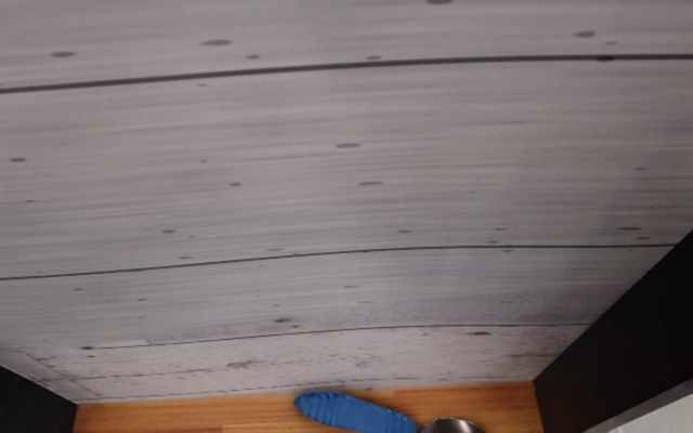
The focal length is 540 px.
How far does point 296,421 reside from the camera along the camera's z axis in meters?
0.378

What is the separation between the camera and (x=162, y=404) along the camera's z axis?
0.385 m

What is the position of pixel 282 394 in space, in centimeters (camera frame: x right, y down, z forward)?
(-4.6, 12.8, 38.7)

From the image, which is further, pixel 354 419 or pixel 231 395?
pixel 231 395

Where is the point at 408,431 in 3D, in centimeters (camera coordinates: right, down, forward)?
(4.2, 14.4, 36.1)

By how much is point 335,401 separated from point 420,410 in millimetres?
62

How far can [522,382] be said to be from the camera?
38.9cm

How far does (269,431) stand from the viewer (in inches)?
14.74

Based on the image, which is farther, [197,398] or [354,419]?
[197,398]

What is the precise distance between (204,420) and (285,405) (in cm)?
5.7

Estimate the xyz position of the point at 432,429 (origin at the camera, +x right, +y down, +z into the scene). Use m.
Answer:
(0.059, 0.146, 0.370)

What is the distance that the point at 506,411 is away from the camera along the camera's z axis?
1.242 ft

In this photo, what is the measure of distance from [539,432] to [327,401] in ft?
0.484

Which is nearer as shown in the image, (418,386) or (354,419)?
(354,419)

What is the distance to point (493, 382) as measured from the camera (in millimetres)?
389

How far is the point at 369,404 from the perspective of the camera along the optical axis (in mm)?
368

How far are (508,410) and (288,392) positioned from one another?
15.6cm

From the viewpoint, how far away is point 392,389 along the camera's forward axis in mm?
388

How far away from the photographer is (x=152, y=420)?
380mm

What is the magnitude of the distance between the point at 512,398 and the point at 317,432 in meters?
0.139

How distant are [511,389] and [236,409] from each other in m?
0.196
